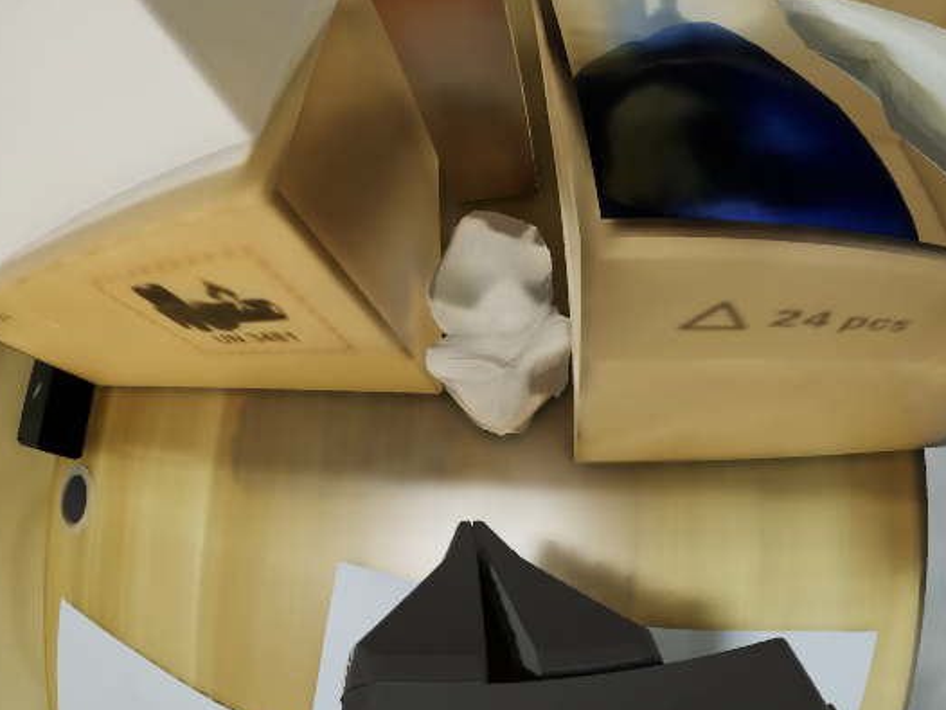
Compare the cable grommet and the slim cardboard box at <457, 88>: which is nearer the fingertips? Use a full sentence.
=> Weighing the cable grommet against the slim cardboard box at <457, 88>, the one closer to the hand is the slim cardboard box.
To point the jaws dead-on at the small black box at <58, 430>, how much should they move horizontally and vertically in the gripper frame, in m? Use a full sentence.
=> Aligning the claw with the small black box at <58, 430> in the gripper frame takes 0.322 m to the left and 0.044 m down.
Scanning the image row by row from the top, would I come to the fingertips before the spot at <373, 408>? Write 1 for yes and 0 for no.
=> 0.
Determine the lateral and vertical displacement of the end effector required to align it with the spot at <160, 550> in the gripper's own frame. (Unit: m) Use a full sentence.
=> Getting the TCP in line with the spot at <160, 550> takes 0.197 m to the left and 0.106 m down.
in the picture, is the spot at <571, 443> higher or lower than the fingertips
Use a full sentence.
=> In the picture, the spot at <571, 443> appears higher than the fingertips.
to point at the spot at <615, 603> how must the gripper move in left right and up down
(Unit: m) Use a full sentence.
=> Aiming the tool tip at the spot at <615, 603> without moving forward requires 0.074 m to the right and 0.071 m down.
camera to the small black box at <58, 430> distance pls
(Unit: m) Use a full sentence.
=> In camera coordinates, the small black box at <58, 430> has a depth of 0.299 m.
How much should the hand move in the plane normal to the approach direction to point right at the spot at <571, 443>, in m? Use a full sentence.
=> To center the spot at <571, 443> on the tool axis, the gripper moves 0.056 m to the right and 0.013 m down.
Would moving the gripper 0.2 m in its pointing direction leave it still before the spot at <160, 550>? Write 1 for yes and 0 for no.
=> 0
